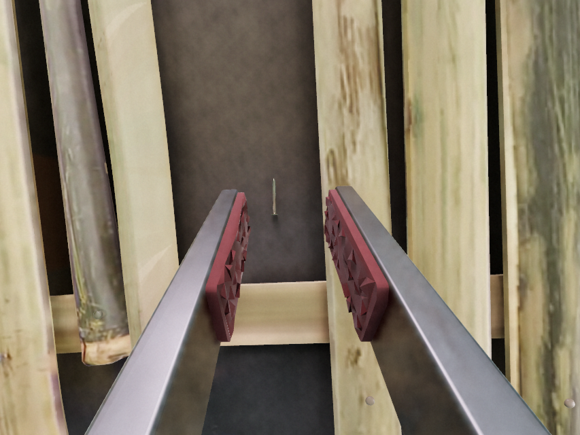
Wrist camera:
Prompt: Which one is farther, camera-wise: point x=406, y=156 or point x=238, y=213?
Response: From the camera's viewpoint, the farther of point x=406, y=156 and point x=238, y=213 is point x=406, y=156.

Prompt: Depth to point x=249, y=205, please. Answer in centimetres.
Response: Point x=249, y=205 appears at a camera distance of 12.3 centimeters.

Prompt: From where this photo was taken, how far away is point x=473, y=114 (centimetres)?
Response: The distance between the lens and point x=473, y=114 is 10.4 centimeters.

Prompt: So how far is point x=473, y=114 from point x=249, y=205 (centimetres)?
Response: The segment joining point x=473, y=114 and point x=249, y=205 has a length of 11.0 centimeters.

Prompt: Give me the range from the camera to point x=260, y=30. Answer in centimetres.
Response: From the viewpoint of this photo, point x=260, y=30 is 12.1 centimeters away.

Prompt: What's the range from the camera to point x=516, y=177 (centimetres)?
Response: Relative to the camera, point x=516, y=177 sits at a depth of 10.8 centimeters.

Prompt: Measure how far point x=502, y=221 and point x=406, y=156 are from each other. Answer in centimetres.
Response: Going straight from point x=502, y=221 to point x=406, y=156 covers 5.5 centimeters.

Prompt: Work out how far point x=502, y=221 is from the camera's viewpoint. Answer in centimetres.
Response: The camera depth at point x=502, y=221 is 11.3 centimeters.

